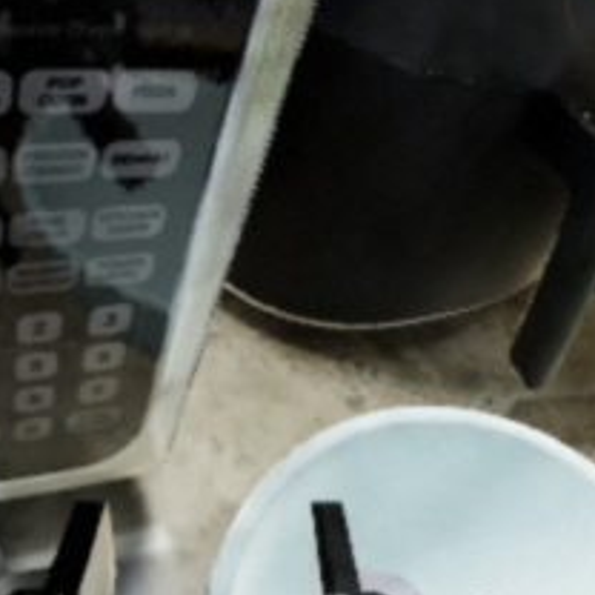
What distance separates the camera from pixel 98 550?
5.61 inches

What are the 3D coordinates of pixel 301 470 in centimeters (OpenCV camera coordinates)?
(0.2, 5.3, 21.7)

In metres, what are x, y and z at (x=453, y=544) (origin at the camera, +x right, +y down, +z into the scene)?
(0.063, 0.098, 0.273)

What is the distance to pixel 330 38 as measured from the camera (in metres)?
0.27

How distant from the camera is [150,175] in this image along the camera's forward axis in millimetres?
154

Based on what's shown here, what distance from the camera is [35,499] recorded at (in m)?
0.26

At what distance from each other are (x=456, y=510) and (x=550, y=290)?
0.11 metres

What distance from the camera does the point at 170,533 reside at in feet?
0.90

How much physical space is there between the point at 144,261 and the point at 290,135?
14.9 cm

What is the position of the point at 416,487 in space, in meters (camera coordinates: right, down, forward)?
(0.045, 0.071, 0.264)

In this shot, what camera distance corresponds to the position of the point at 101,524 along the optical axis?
148 millimetres

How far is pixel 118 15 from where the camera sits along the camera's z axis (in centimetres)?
12.3

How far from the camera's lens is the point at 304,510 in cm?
23.4

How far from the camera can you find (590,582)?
255 millimetres
